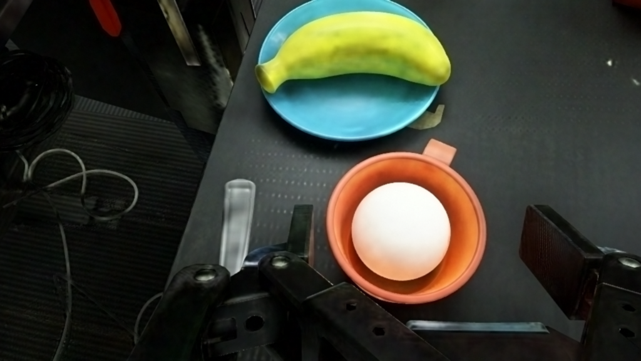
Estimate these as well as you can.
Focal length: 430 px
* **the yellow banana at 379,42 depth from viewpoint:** 8.3 in.
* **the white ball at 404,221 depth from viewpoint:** 6.3 in.
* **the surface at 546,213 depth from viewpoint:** 5.8 in.
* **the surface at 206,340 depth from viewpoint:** 4.3 in.
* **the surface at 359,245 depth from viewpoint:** 6.7 in.
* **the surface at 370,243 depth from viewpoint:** 6.5 in.
